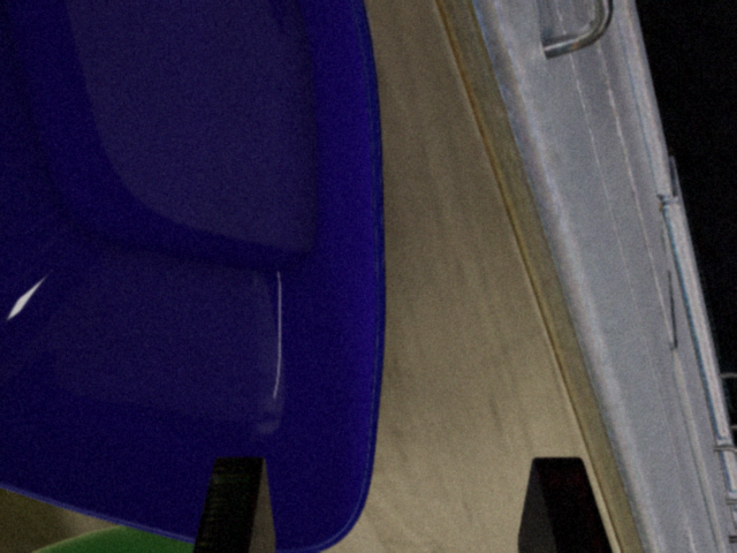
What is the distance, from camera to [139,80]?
0.222 metres

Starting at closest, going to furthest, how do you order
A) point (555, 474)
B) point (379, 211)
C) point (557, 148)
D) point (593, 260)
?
point (555, 474)
point (379, 211)
point (557, 148)
point (593, 260)

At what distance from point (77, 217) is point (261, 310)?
0.271 feet

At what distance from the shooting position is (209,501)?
8.9 cm

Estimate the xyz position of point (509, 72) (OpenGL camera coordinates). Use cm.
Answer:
(4.9, 7.0, -23.9)

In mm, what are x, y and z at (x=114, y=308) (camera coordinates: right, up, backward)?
(-93, -12, -256)

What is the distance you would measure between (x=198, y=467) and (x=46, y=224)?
0.111 m

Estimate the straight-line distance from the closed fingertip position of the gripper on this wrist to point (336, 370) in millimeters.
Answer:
112

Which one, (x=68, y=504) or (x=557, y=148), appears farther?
(x=557, y=148)

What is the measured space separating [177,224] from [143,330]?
0.040m

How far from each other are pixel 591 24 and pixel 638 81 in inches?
21.21

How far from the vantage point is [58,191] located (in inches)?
10.21

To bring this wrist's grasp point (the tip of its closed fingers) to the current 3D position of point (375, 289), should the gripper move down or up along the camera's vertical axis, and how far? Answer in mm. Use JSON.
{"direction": "up", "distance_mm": 29}

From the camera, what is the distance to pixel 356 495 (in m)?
0.176

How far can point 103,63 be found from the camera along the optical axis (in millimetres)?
223

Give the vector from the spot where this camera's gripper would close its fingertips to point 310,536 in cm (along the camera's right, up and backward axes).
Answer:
(-2.0, -4.1, -9.1)

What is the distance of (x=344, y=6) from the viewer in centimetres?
14.8

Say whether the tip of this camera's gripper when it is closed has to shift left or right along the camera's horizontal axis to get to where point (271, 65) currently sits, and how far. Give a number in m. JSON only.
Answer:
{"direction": "left", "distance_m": 0.033}

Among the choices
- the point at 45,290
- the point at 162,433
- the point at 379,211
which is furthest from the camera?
the point at 45,290

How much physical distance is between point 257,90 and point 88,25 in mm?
58

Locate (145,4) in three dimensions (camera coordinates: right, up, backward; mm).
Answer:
(-67, 81, -208)

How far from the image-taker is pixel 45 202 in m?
0.259

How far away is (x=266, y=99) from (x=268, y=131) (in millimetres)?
10

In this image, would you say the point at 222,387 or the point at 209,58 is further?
the point at 222,387

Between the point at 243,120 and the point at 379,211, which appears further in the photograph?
the point at 243,120

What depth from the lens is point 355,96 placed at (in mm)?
159

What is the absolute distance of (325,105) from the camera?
0.644ft
